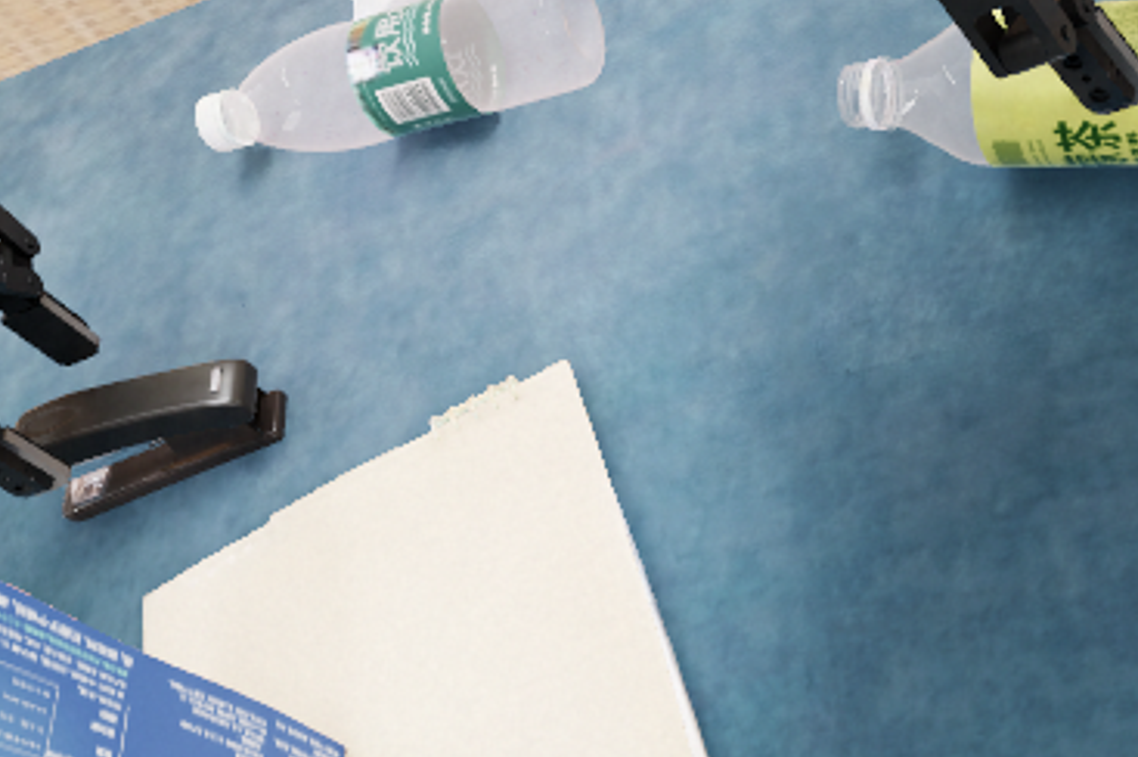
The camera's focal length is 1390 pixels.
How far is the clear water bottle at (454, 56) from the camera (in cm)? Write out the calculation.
Physical size ≈ 20.9 cm
Edges: (226, 122), (599, 15)
Size in the image = √((599 - 226)² + (122 - 15)²) = 388 px
Depth = focal length × physical size / size in the image = 1390 × 20.9 / 388 = 74.9 cm
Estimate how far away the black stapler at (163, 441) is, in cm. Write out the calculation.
Physical size ≈ 5.4 cm
Edges: (136, 375), (179, 480)
Size in the image = √((179 - 136)² + (480 - 375)²) = 113 px
Depth = focal length × physical size / size in the image = 1390 × 5.4 / 113 = 66.4 cm
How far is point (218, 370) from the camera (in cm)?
62.4
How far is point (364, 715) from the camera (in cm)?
52.9
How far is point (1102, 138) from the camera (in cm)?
51.5
